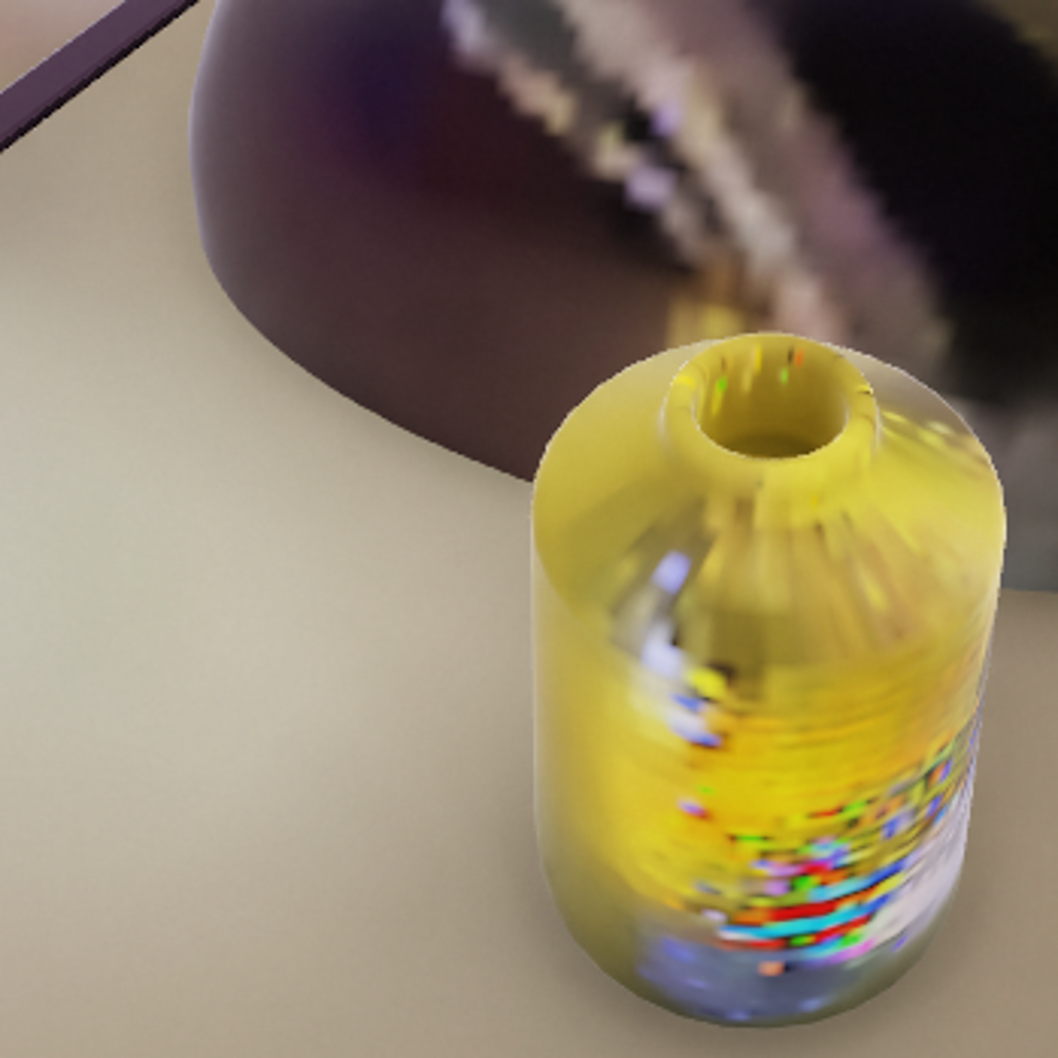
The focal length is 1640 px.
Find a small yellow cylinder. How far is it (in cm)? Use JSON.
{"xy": [713, 653], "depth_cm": 20.3}
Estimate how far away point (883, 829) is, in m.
0.229
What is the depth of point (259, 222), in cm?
35.7
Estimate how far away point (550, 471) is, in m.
0.226
